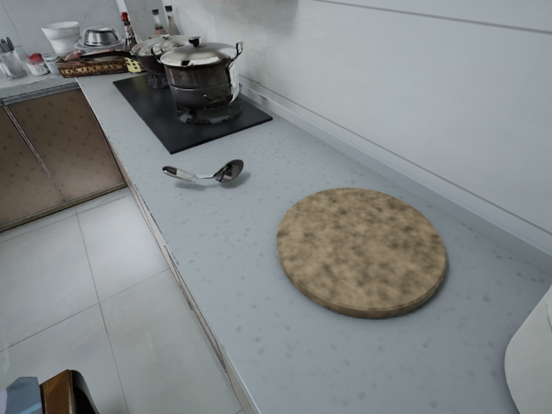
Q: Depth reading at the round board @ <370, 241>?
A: 0.62 m
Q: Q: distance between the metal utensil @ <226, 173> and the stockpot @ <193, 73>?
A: 0.39 m
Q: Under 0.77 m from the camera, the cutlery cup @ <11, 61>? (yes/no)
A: no
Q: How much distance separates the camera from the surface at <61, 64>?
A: 1.54 m
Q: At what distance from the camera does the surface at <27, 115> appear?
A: 1.67 m
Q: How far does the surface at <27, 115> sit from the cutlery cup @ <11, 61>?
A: 0.27 m
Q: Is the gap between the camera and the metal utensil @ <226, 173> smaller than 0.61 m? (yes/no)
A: no
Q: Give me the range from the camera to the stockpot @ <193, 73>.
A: 0.97 m
